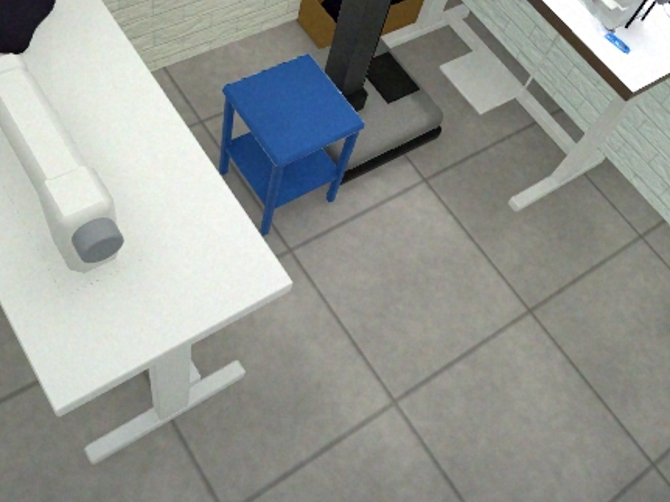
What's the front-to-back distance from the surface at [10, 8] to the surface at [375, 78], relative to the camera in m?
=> 0.92m.
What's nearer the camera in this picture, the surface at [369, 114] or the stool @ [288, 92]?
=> The stool @ [288, 92].
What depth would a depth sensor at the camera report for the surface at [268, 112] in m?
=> 2.06m.
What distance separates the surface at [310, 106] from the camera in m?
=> 2.10m.
